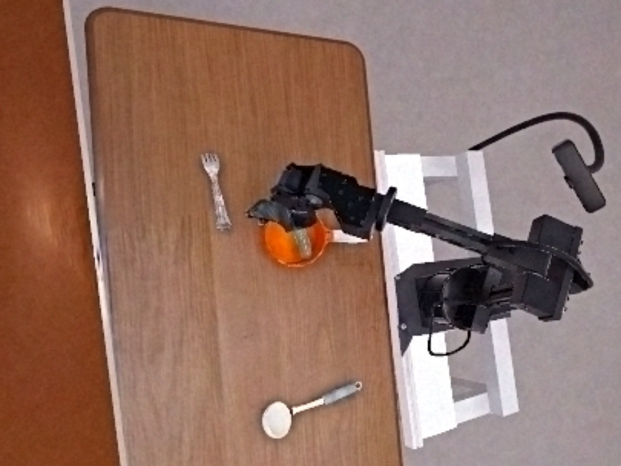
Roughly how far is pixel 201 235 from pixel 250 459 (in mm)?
317

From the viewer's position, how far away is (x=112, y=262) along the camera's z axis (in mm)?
705

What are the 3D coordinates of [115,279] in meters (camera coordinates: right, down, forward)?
(-0.241, 0.060, 0.703)

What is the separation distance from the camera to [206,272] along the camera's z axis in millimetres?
740

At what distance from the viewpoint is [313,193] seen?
21.43 inches

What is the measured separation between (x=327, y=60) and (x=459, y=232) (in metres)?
0.44

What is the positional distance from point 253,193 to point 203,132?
108mm

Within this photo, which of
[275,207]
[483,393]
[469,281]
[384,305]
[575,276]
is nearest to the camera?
[575,276]

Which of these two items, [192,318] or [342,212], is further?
[192,318]

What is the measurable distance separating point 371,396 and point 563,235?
16.89 inches

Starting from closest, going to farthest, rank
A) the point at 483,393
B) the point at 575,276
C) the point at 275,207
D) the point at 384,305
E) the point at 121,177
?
the point at 575,276 → the point at 275,207 → the point at 121,177 → the point at 384,305 → the point at 483,393

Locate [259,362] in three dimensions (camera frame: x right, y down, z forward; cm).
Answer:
(-7.0, 18.5, 74.9)

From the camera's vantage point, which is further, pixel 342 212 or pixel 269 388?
pixel 269 388

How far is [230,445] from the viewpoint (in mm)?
722

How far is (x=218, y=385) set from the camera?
727mm

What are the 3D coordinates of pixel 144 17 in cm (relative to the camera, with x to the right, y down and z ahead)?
(-22.0, -29.3, 75.5)

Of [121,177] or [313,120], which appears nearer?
[121,177]

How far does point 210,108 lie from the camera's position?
0.77 metres

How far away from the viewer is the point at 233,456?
72.2 cm

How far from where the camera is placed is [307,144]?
81.3 cm

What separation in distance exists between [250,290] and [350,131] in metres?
0.30

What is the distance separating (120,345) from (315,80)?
47.5cm

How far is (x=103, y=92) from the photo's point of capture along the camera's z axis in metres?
0.73
